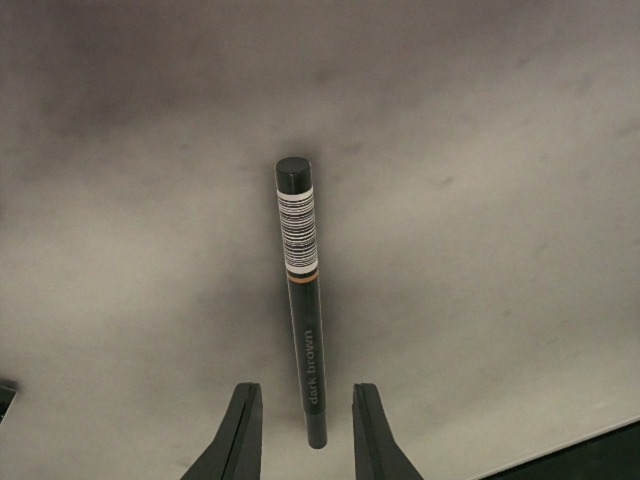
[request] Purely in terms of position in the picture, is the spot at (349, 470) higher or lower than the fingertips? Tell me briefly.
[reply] In the picture, the spot at (349, 470) appears lower than the fingertips.
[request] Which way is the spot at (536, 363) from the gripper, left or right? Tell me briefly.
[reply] Right, judging by the image.
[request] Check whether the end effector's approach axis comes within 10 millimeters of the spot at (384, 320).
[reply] nope
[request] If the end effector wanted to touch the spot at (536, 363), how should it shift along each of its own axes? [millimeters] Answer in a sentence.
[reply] Go 95 millimeters right, 12 millimeters down and 49 millimeters forward.
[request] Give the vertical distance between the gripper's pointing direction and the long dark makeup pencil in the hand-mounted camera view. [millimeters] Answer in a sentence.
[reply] Moving 36 millimeters up aligns it.
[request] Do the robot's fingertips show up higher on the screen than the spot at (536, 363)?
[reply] Nope.
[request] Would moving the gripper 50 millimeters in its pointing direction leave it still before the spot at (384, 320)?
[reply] nope
